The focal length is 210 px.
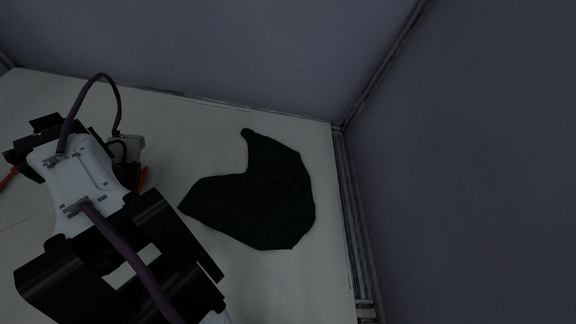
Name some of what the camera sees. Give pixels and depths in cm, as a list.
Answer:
- dark green napkin (275, 170): 63.5 cm

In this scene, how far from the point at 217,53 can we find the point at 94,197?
0.626 m

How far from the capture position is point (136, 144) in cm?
44.4

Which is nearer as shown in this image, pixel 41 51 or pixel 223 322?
pixel 223 322

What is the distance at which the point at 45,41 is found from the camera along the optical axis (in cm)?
64.6

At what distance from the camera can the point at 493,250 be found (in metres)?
0.342

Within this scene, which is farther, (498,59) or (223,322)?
(498,59)

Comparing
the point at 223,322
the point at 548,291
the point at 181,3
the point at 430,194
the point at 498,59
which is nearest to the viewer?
the point at 223,322

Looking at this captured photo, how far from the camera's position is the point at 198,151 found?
0.656m

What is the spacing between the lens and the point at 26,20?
0.597 meters

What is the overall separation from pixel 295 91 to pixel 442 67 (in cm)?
45.4

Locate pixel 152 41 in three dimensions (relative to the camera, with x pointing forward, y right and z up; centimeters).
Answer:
(64.1, -42.1, 37.5)

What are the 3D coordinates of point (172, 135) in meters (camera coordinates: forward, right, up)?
(0.666, -0.372, 0.085)

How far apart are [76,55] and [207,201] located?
67.2 centimetres

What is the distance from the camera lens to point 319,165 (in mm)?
731

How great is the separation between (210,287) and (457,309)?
458 millimetres

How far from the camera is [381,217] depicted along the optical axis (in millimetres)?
630

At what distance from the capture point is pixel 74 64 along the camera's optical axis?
2.324ft
